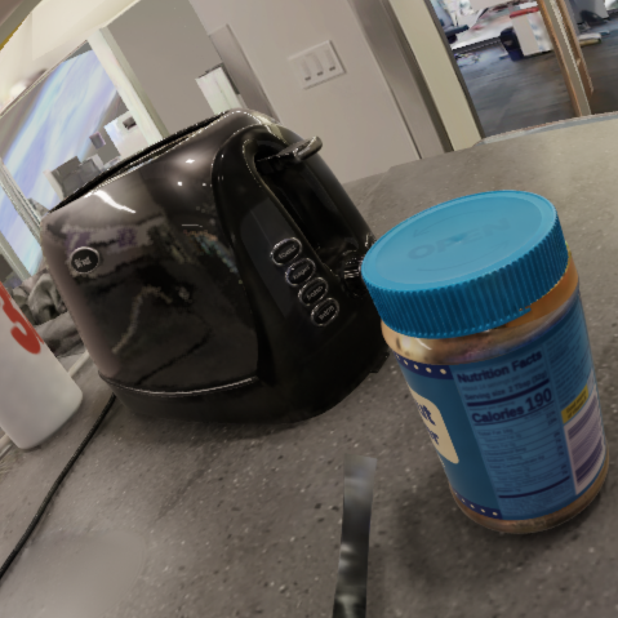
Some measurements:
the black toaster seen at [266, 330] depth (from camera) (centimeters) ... 34.1
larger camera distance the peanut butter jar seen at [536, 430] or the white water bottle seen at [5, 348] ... white water bottle
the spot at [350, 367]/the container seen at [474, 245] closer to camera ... container seen at [474, 245]
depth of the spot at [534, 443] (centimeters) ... 19.4
